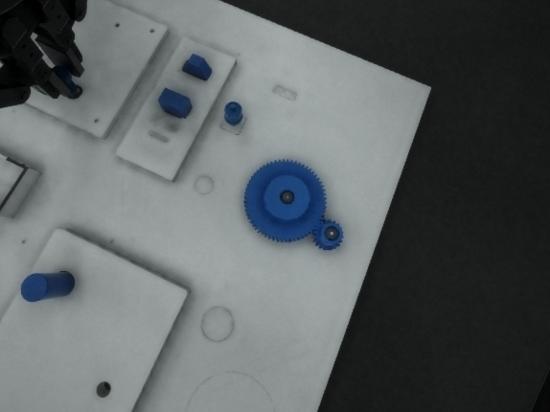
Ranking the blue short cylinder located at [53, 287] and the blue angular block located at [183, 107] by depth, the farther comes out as the blue angular block.
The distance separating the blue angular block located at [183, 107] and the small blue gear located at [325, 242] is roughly 14 cm.
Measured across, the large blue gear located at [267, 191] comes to 6 cm.
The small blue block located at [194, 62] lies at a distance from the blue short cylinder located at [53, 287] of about 18 cm.
